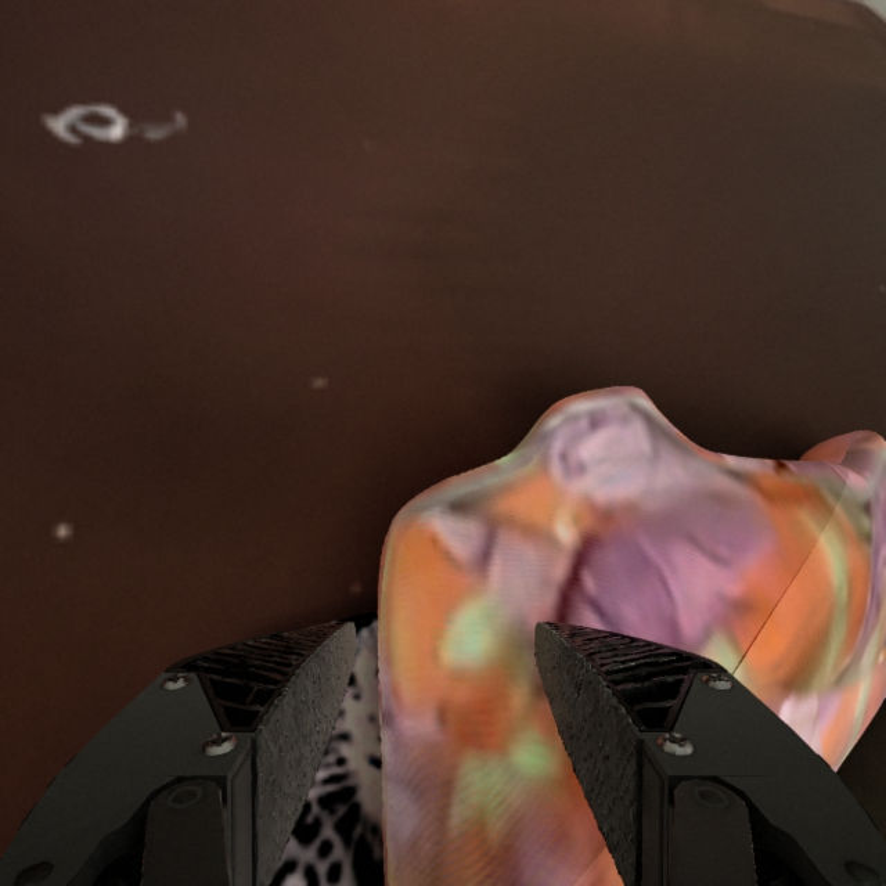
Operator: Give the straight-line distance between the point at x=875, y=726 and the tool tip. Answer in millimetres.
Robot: 240 mm.
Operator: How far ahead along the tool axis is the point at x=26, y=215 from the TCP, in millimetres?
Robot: 62 mm.
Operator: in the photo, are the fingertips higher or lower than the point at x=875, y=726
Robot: Higher.
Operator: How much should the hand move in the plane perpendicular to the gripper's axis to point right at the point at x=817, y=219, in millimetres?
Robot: Right: 239 mm and up: 194 mm.
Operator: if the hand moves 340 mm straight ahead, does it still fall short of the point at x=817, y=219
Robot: No.
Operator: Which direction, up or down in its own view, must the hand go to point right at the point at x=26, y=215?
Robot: Up.
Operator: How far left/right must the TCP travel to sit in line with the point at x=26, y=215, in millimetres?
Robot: Left: 168 mm.
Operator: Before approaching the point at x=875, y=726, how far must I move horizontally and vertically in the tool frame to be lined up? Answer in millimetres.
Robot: Right: 205 mm and down: 81 mm.
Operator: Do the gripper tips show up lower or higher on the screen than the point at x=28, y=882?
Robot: Higher.
